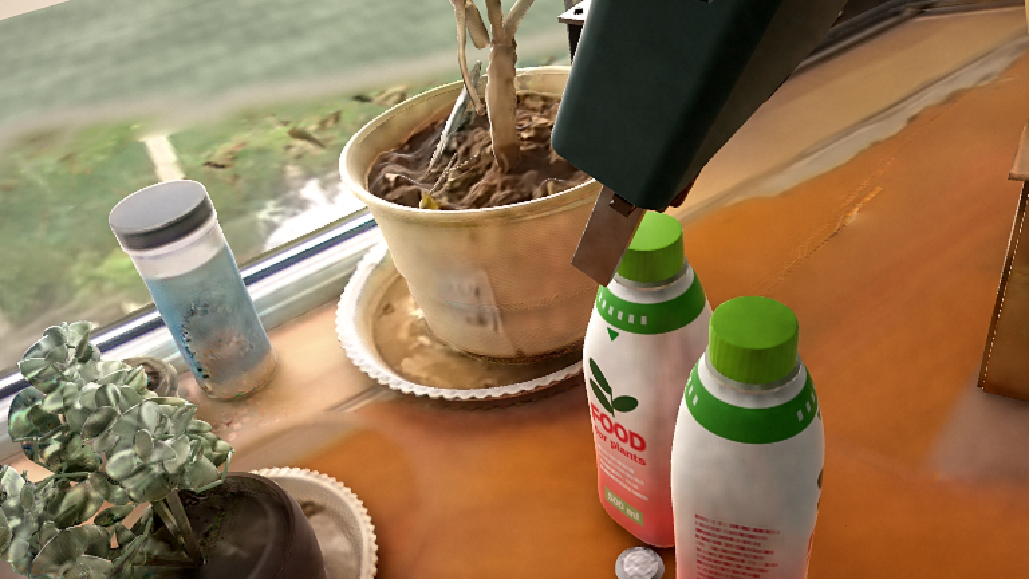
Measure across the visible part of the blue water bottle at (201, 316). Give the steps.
Actual span ≈ 5.8 cm
Edge pixels: (170, 332), (249, 294)
Apparent span = √((249 − 170)² + (332 − 294)²) = 88 px
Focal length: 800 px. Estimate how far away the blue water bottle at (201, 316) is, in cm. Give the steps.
Distance from the camera = focal length × actual span ÷ apparent span = 800 × 5.8 ÷ 88 = 52.7 cm
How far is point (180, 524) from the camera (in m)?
0.383
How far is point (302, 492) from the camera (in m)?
0.482
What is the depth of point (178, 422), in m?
0.353
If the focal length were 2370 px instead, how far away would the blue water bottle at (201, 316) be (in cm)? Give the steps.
Distance from the camera = focal length × actual span ÷ apparent span = 2370 × 5.8 ÷ 88 = 156.2 cm
